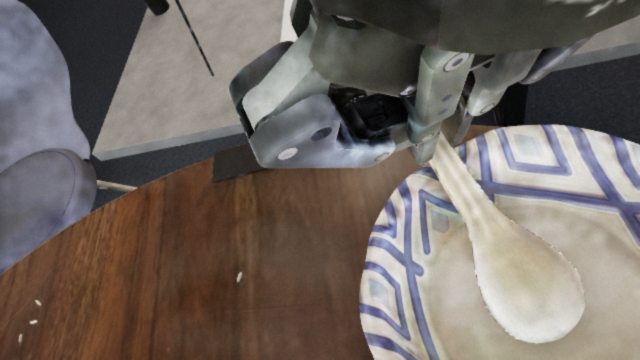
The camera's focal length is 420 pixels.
Find the depth of the spoon at <518, 258>.
about 17.5 centimeters
From the camera's viewpoint, is the spot at pixel <568, 140> closer in than the spot at pixel <295, 268>? Return a boolean.
true
Give an estimate of the distance between the spoon at <518, 258> and the spot at pixel <260, 331>.
about 13.9 centimeters
What's the depth of the spot at pixel <497, 224> in this frame?
about 17.8 centimeters
Okay, the spot at pixel <260, 331> versus the spot at pixel <266, 70>: which one's closer to the camera?
the spot at pixel <266, 70>
Is it the case that the spot at pixel <401, 221> lies farther from the camera than the spot at pixel <384, 95>? Return a boolean.
true
